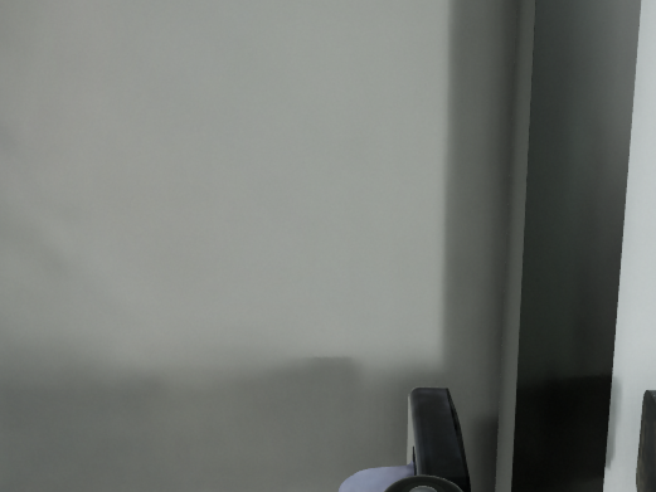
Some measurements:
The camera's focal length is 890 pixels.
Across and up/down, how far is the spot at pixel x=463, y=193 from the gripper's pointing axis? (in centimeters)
left 1.3 / up 4.2
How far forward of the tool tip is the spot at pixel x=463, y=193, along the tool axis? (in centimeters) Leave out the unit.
2.1
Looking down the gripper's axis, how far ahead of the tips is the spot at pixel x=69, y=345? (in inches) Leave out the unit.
0.7
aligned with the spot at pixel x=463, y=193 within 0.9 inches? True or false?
false
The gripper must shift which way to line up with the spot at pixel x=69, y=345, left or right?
left
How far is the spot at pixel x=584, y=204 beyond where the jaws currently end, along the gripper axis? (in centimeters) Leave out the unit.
0.6
